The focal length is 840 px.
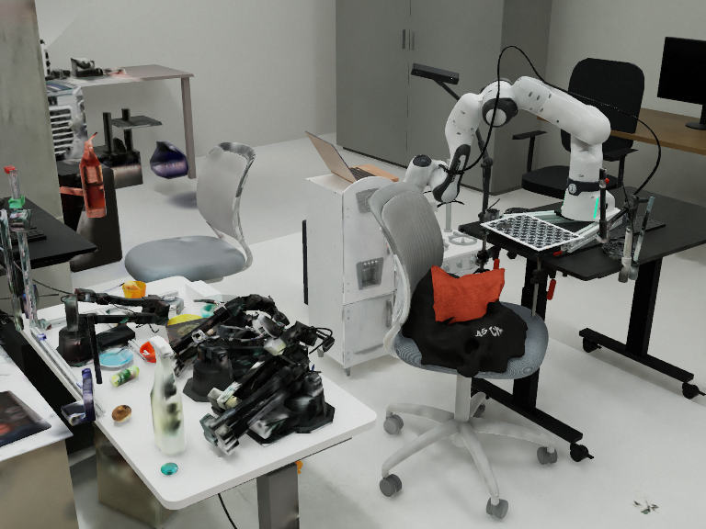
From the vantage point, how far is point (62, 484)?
2.151 meters

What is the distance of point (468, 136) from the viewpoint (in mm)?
3016

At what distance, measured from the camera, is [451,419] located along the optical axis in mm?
2988

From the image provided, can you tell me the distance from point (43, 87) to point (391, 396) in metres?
2.135

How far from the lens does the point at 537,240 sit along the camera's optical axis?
2.819 meters

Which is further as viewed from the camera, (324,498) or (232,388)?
(324,498)

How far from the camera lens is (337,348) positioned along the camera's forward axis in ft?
11.627

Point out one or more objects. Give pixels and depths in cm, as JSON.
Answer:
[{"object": "grey office chair", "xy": [406, 241], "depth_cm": 286.5}, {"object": "laptop", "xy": [337, 167], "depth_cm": 341.5}, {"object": "black bag", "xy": [464, 353], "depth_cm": 257.9}]

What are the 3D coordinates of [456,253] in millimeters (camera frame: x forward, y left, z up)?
(3708, -457, 47)

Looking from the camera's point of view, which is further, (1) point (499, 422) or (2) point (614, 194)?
(2) point (614, 194)

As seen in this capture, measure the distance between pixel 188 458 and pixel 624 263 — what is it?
5.122ft

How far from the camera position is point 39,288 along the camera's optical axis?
4164 mm

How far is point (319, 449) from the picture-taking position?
80.65 inches

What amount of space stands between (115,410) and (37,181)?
88.23 inches

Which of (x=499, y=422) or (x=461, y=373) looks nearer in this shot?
(x=461, y=373)

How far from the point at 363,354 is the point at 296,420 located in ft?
4.905

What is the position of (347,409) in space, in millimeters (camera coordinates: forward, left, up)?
(2184, 16, -377)

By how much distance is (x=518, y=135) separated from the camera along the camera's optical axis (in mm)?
4844
